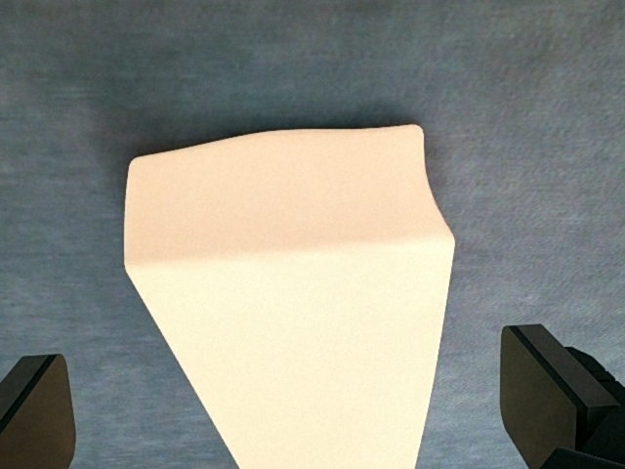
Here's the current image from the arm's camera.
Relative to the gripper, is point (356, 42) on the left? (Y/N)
N
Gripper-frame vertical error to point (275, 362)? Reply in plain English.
In the gripper's frame, the vertical correction needed to align with point (275, 362) is 1.3 in down.
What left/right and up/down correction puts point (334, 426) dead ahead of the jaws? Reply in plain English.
0.8 in to the right and 3.2 in down should do it.
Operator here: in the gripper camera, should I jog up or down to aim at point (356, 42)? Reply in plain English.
Up, as the camera sees it.
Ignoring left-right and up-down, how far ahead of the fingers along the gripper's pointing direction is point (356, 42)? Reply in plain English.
1.9 in along the approach axis.
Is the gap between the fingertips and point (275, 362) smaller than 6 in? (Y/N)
Y
